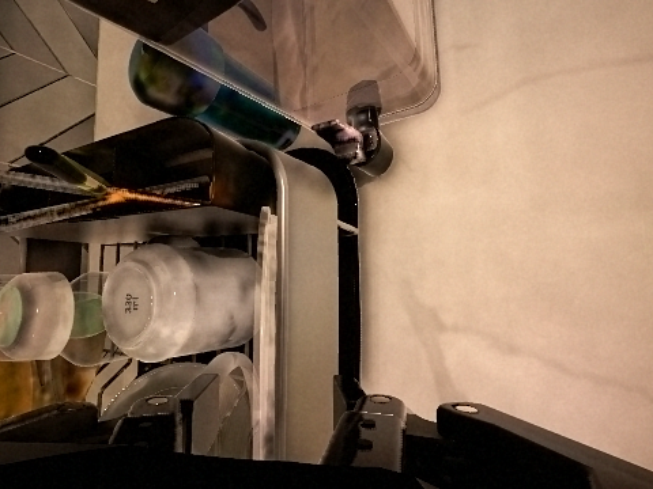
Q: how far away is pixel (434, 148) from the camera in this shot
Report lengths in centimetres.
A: 30.2
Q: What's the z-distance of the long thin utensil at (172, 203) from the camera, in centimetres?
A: 24.3
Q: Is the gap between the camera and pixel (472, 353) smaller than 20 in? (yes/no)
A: Yes
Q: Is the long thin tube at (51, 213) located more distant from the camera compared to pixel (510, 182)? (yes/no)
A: No
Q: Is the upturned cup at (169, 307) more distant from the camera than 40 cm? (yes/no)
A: No
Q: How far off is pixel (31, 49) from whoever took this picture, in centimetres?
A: 48.4
